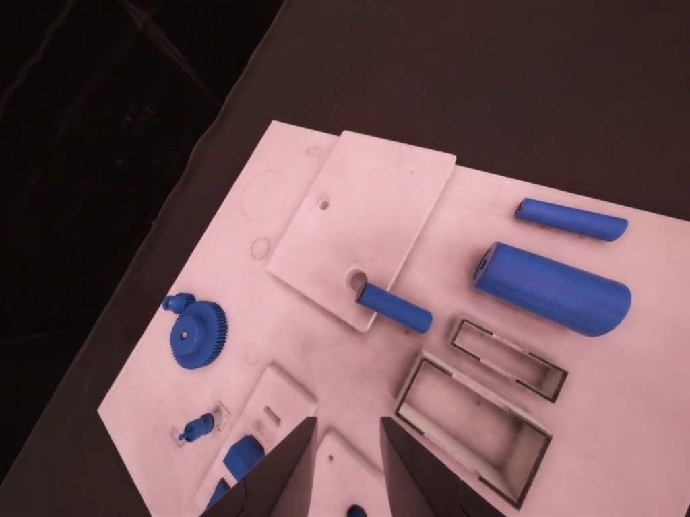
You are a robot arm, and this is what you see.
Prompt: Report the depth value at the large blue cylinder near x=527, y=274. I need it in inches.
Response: 4.3

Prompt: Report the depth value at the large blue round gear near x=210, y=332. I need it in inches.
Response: 7.6

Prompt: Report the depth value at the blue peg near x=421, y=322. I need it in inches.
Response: 5.2

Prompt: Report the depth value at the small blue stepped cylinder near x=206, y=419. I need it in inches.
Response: 6.5

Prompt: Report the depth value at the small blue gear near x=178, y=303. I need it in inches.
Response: 8.1

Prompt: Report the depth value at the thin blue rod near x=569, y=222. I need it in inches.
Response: 5.0

